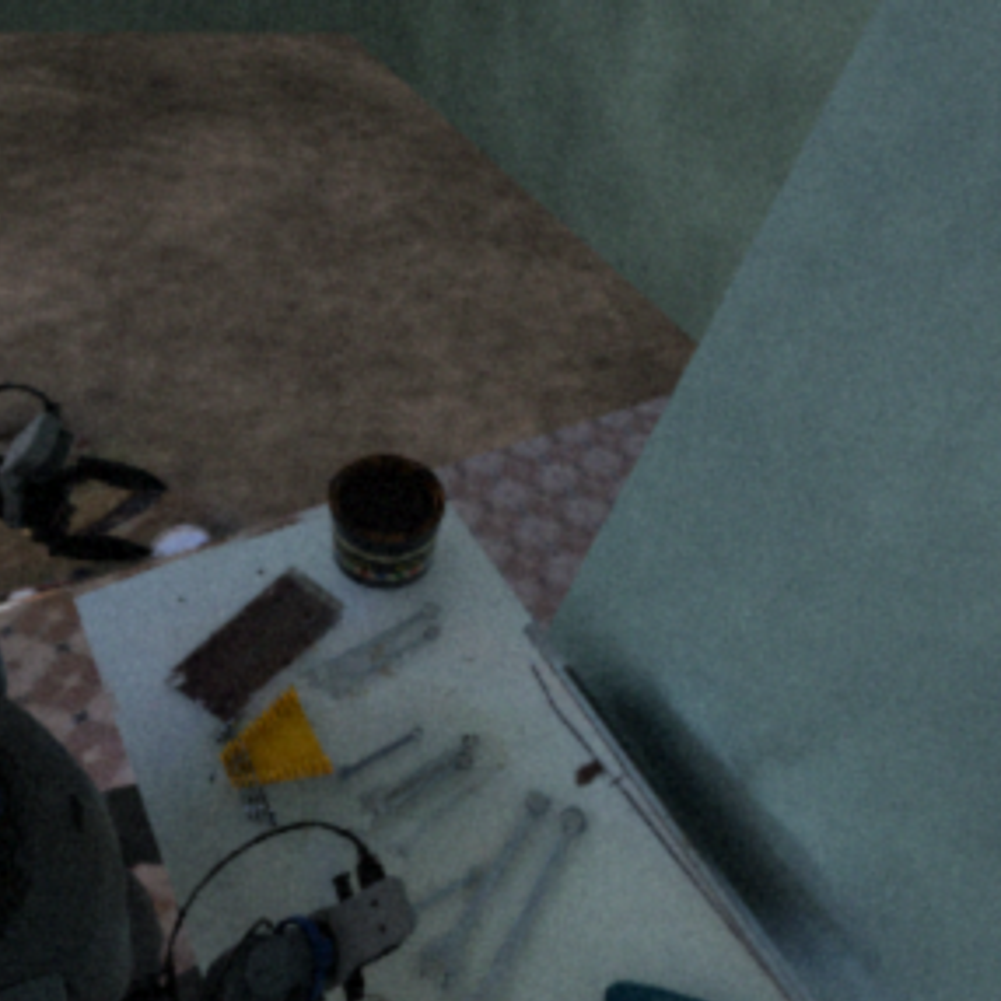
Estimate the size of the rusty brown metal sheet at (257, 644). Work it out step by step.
True span ~ 19.0 cm
Edge pixels: (199, 703), (311, 591)
Span in pixels = sqrt((311 - 199)**2 + (703 - 591)**2) = 158 px
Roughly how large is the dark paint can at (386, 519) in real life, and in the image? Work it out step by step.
True span ~ 19.1 cm
Edge pixels: (386, 455), (386, 591)
Span in pixels = 591 - 455 = 136 px
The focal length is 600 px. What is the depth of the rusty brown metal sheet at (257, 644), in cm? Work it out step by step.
Depth = focal length * true span / span in pixels = 600 * 19.0 / 158 = 72.2 cm
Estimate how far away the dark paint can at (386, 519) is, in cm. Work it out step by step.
Depth = focal length * true span / span in pixels = 600 * 19.1 / 136 = 84.3 cm
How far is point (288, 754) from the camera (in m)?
0.691
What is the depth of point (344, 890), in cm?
55.2
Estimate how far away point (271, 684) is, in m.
0.730
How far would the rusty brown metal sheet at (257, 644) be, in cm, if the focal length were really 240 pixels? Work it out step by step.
Depth = focal length * true span / span in pixels = 240 * 19.0 / 158 = 28.9 cm
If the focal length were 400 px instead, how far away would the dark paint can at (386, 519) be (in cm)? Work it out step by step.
Depth = focal length * true span / span in pixels = 400 * 19.1 / 136 = 56.2 cm
